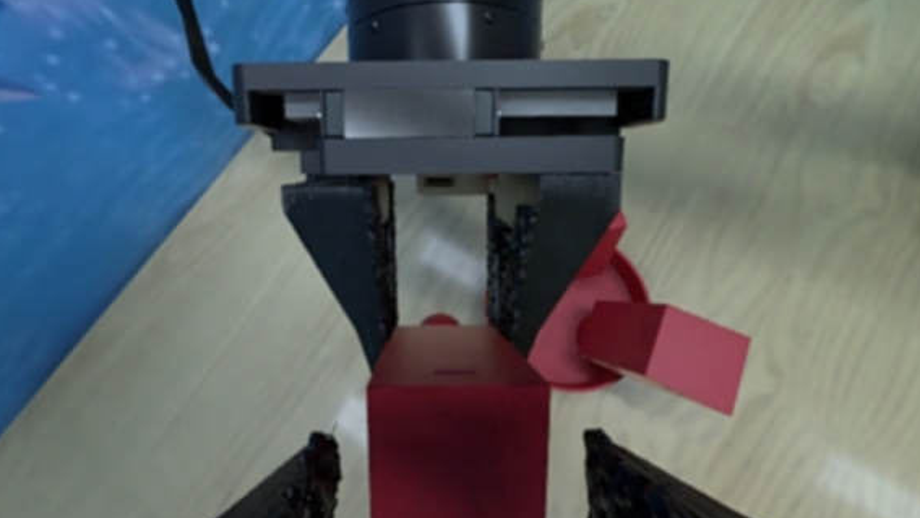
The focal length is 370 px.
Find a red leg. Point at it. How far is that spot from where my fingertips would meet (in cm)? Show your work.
Where the fingertips would meet: at (458, 458), depth: about 8.5 cm
Red leg: at (422, 418), depth: about 7.1 cm
Forward = object depth - fingertip depth = 7.1 - 8.5 = -1.4 cm
Right of the fingertips: about -0.8 cm
Down from the fingertips: about -1.7 cm
Straight-line distance = sqrt(forward^2 + right^2 + down^2) = sqrt((-1.4)^2 + (-0.8)^2 + (-1.7)^2) = 2.3 cm
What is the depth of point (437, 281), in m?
0.283
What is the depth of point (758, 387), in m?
0.233
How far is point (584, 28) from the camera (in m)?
0.332
